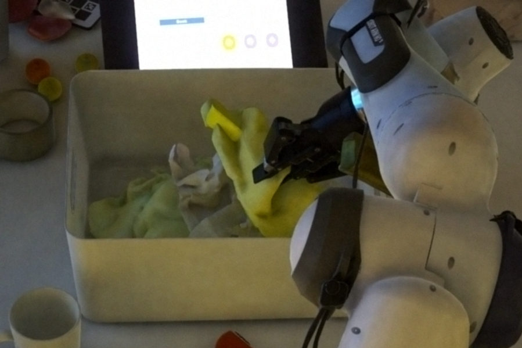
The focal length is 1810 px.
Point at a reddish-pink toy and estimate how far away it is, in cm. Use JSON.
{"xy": [50, 25], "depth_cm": 254.4}
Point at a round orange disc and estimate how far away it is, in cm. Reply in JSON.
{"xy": [33, 75], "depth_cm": 247.1}
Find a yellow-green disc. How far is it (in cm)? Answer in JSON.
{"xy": [54, 88], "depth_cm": 245.2}
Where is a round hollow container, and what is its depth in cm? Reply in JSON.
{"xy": [11, 111], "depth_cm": 242.8}
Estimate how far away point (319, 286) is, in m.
1.526
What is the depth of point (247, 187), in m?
2.145
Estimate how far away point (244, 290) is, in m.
2.168
